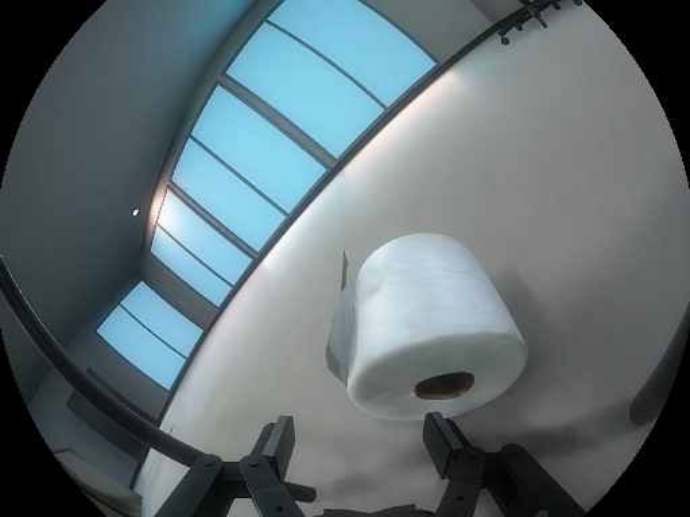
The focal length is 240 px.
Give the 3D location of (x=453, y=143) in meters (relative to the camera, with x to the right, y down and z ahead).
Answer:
(0.277, -0.295, 0.529)

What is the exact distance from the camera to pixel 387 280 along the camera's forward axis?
0.151 m

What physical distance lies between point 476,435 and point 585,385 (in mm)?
86

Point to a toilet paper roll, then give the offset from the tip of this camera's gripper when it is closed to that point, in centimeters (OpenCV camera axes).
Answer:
(392, 339), offset (1.5, -5.7, -0.4)

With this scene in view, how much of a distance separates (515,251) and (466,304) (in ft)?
0.494

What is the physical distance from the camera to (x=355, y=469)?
0.176m

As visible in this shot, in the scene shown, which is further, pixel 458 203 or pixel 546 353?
pixel 458 203

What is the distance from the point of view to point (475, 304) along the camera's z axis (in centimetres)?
11.1

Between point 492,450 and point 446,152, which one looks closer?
point 492,450

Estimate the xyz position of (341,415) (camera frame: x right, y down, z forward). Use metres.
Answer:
(-0.004, 0.189, 0.250)

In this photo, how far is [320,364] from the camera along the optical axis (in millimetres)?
371

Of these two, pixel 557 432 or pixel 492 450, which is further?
pixel 492 450

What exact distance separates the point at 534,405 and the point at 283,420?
16.1cm

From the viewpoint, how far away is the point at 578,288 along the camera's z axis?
125mm

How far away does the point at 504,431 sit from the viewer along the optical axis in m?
0.111

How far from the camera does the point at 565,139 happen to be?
0.672 feet

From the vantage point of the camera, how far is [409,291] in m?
0.131

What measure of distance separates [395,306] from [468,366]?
5.5cm
